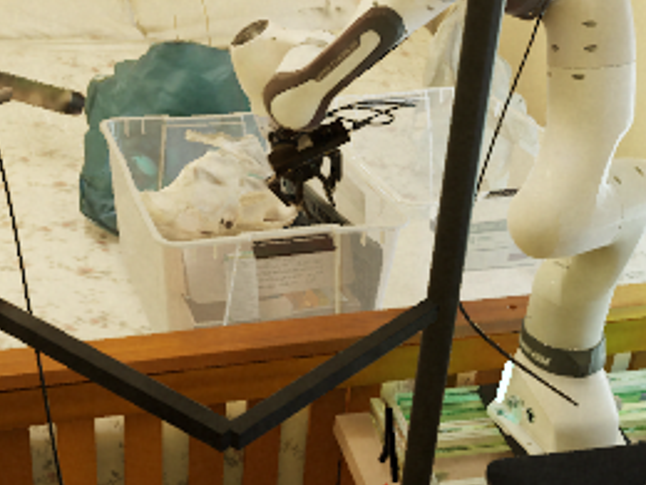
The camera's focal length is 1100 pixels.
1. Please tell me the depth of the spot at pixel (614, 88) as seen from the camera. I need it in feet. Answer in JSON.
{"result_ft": 4.6}
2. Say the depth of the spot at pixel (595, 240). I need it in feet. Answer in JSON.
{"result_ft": 4.7}
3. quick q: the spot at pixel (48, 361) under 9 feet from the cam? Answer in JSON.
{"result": true}
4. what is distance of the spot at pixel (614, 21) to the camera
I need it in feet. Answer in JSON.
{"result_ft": 4.5}
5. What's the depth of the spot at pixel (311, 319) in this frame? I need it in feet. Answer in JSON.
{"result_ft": 5.4}
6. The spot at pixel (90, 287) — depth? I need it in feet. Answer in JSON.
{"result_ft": 6.3}
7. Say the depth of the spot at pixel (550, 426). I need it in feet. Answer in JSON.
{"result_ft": 5.0}
